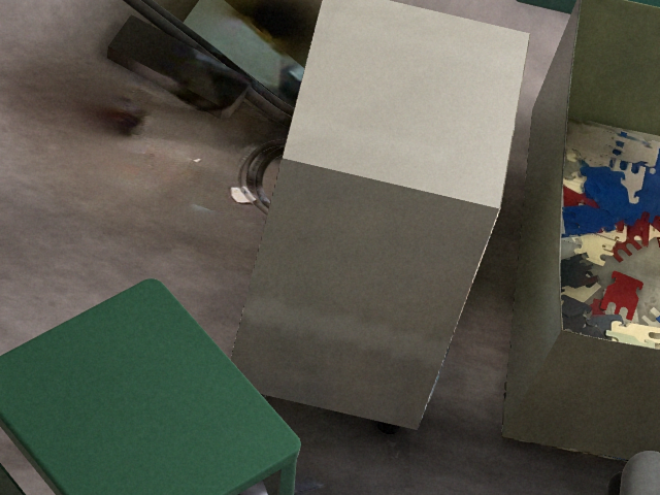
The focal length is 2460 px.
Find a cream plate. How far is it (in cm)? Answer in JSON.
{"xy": [588, 292], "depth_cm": 396.2}
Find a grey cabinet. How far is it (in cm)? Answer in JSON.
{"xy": [336, 338], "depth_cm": 358.8}
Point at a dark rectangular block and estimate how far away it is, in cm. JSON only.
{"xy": [177, 74], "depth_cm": 415.2}
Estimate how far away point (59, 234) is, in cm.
393.9
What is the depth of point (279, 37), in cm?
428.6
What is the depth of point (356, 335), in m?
3.575
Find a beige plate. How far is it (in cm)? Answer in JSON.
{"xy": [586, 145], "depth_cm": 411.6}
